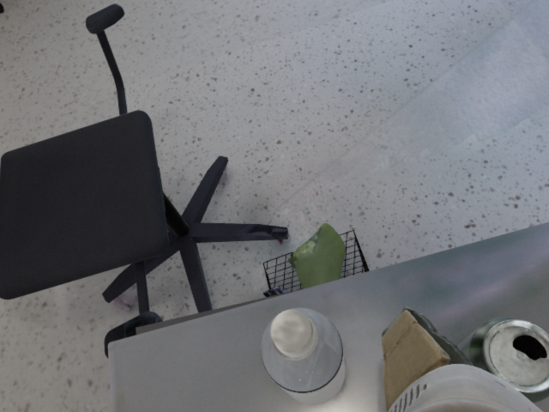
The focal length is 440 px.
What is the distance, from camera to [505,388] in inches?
7.22

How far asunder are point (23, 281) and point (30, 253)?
0.069m

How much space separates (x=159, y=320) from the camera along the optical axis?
0.714 m

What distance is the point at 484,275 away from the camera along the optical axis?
484 millimetres

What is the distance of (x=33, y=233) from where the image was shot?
103.3 centimetres

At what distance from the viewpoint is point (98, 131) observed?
1.160 m

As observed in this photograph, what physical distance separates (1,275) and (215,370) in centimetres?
77.5

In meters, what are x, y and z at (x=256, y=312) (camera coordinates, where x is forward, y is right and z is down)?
(0.501, -0.021, 0.123)

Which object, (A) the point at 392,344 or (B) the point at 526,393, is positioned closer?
(A) the point at 392,344

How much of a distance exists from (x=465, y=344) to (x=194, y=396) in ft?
0.921

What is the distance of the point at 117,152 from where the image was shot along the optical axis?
1115 millimetres

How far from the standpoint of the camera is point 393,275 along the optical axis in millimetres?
499

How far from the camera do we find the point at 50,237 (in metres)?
1.021

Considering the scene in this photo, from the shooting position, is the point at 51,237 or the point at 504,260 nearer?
the point at 504,260

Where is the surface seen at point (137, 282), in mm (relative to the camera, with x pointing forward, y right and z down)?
(1011, -324, 182)

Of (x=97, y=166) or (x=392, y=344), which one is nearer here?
(x=392, y=344)

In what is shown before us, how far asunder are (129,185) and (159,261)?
0.394m
